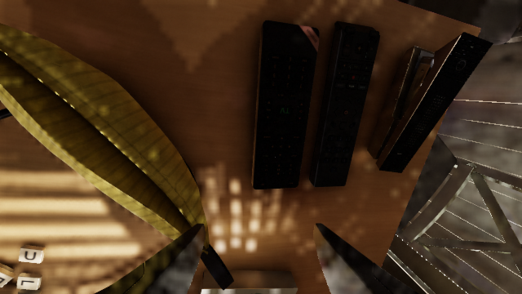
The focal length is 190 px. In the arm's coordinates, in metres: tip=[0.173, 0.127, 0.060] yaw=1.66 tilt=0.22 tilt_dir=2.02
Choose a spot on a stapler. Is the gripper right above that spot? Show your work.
Stapler: pixel (413, 117)
Going straight down, the gripper lands at: (240, 157)
Offset right in the image ≈ 0.177 m
Offset up in the image ≈ 0.047 m
Image right, in the arm's axes = (cos(yaw), sin(yaw)) = (cos(1.66), sin(1.66)) = (-0.089, 0.996)
Image up, in the arm's axes = (-sin(yaw), cos(yaw)) = (-0.996, -0.089)
Move = offset right · image right + offset up · image up = 0.177 · (-0.089, 0.996) + 0.047 · (-0.996, -0.089) = (-0.063, 0.172) m
Goal = tip + move = (0.173, 0.127) + (-0.063, 0.172) = (0.110, 0.299) m
Length of the move = √((-0.063)² + 0.172²) = 0.183 m
Lined up (within 0.02 m)? 0.183 ≥ 0.02, so no
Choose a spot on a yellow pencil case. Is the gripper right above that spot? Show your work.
Yellow pencil case: pixel (43, 98)
Going straight down, the gripper lands at: (240, 157)
Offset right in the image ≈ -0.130 m
Offset up in the image ≈ 0.071 m
Image right, in the arm's axes = (cos(yaw), sin(yaw)) = (cos(1.66), sin(1.66)) = (-0.089, 0.996)
Image up, in the arm's axes = (-sin(yaw), cos(yaw)) = (-0.996, -0.089)
Move = offset right · image right + offset up · image up = -0.130 · (-0.089, 0.996) + 0.071 · (-0.996, -0.089) = (-0.059, -0.136) m
Goal = tip + move = (0.173, 0.127) + (-0.059, -0.136) = (0.114, -0.009) m
Length of the move = √((-0.059)² + (-0.136)²) = 0.148 m
Lined up (within 0.02 m)? 0.148 ≥ 0.02, so no
